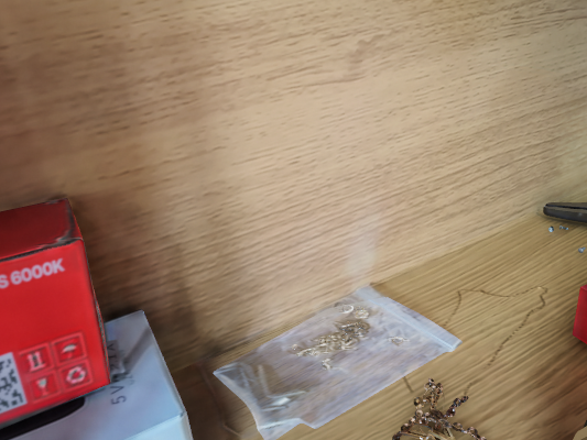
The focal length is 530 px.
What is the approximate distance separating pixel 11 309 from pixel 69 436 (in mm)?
60

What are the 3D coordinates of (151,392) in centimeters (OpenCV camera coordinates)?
(-6.6, 8.0, 25.0)

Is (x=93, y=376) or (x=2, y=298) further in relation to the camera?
(x=93, y=376)

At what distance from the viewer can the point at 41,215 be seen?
0.853 ft

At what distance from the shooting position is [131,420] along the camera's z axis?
0.235 metres

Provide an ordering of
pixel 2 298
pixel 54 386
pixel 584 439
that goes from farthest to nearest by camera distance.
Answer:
pixel 54 386
pixel 2 298
pixel 584 439

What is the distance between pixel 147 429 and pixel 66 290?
6.9cm

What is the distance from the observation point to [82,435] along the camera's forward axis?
0.231 metres

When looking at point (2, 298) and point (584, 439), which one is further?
point (2, 298)

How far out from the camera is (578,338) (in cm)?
30.8

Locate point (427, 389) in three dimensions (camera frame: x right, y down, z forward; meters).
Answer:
(0.074, 0.094, 0.291)

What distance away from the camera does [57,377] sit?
245 mm

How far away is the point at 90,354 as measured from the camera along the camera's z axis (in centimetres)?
24.8

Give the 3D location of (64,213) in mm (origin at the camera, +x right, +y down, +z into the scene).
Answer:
(-110, -3, 259)

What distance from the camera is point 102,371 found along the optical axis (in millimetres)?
254

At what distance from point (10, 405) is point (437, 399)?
0.209 m

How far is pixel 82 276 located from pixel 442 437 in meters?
0.186

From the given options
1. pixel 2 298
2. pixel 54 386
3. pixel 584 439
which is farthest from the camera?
pixel 54 386

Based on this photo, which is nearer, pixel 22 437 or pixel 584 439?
pixel 584 439

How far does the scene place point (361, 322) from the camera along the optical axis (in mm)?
354

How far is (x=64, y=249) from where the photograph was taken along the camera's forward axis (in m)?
0.226

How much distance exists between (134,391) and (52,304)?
5.7 centimetres

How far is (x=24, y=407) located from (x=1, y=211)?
9.6 centimetres
